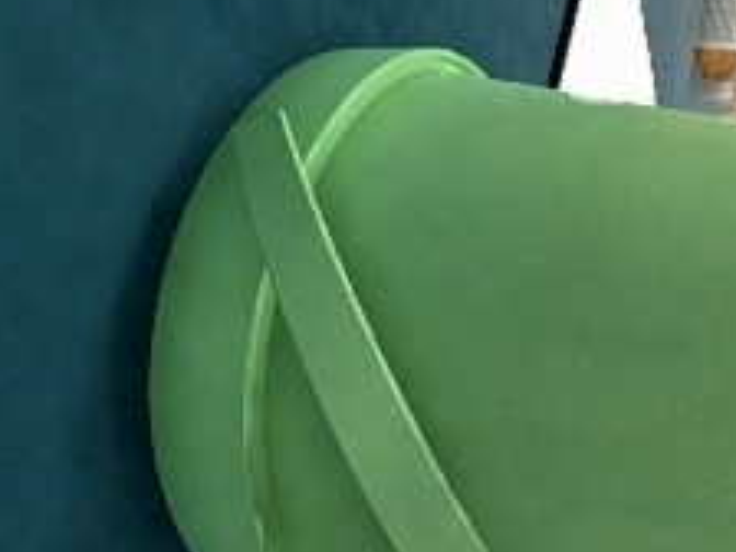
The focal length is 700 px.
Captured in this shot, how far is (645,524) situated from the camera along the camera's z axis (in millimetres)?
107

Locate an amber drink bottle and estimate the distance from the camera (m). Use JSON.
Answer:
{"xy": [734, 34], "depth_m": 0.664}

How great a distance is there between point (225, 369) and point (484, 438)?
4.6 cm

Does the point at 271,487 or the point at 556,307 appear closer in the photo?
the point at 556,307

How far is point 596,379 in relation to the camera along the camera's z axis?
4.26 inches

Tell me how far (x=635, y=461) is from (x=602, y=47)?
309mm

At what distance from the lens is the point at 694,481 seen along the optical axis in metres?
0.10

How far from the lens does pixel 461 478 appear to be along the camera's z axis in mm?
120

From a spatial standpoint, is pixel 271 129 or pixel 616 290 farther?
pixel 271 129

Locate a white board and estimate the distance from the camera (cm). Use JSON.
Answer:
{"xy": [612, 60], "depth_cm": 38.1}

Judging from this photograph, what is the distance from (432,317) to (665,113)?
0.07 metres

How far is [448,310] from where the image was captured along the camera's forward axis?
121 millimetres

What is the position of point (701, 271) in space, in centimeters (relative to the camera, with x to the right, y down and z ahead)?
(5.5, -0.1, 10.5)

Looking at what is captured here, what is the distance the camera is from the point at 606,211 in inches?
4.57

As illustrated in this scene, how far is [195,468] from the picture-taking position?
0.460 feet

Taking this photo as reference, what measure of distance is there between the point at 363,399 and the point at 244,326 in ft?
0.08

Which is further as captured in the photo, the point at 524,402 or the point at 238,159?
the point at 238,159

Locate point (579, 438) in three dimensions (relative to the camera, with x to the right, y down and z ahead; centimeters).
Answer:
(3.5, 2.7, 10.9)

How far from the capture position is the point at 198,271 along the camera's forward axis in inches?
5.44
